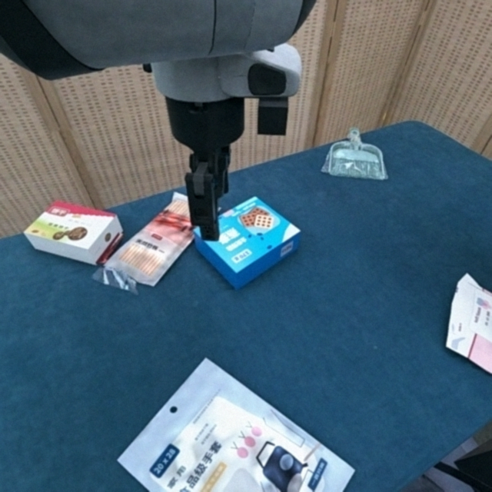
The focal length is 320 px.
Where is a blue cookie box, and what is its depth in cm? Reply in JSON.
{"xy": [250, 255], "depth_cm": 58.7}
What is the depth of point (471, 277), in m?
0.626
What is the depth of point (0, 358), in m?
0.512
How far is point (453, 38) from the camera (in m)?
1.164
